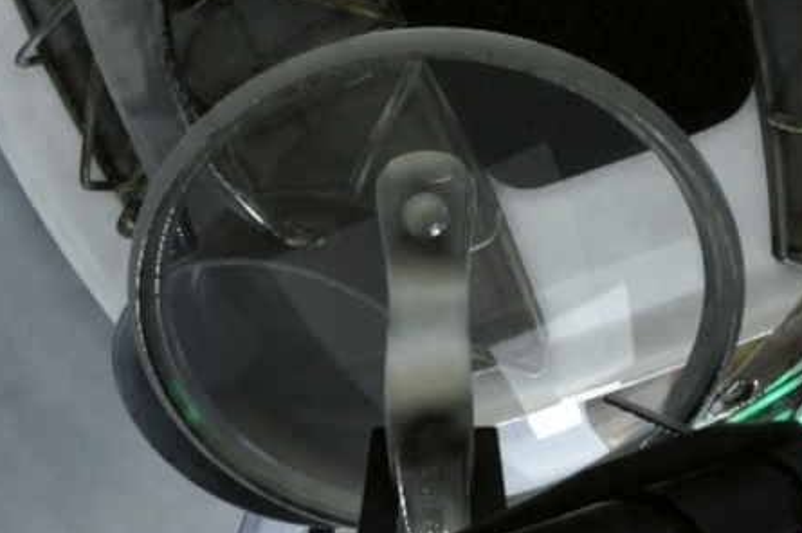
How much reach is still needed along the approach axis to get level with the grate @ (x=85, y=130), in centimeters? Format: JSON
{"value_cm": 14.9}
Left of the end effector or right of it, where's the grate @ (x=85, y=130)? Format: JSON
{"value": "left"}
